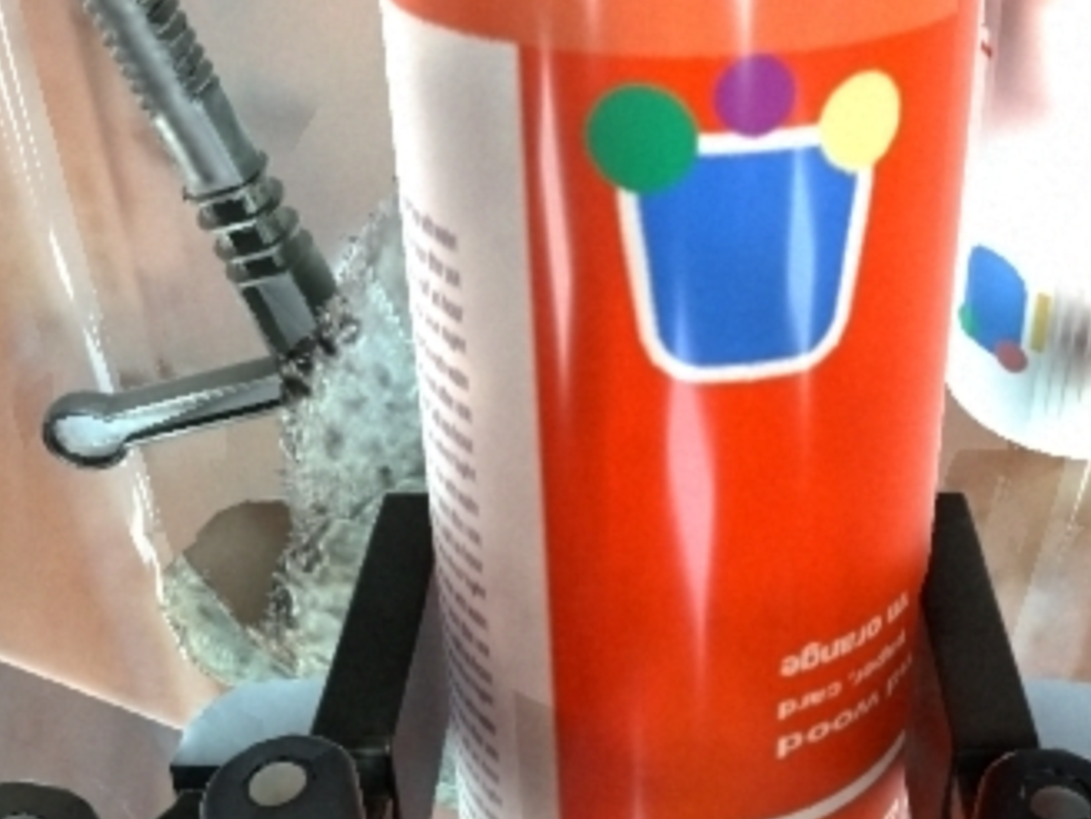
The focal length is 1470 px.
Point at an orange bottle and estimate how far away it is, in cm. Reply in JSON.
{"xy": [720, 128], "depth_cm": 10.2}
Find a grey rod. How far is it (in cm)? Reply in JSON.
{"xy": [271, 238], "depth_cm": 25.4}
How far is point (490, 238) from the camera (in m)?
0.111
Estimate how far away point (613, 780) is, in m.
0.131
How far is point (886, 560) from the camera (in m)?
0.128
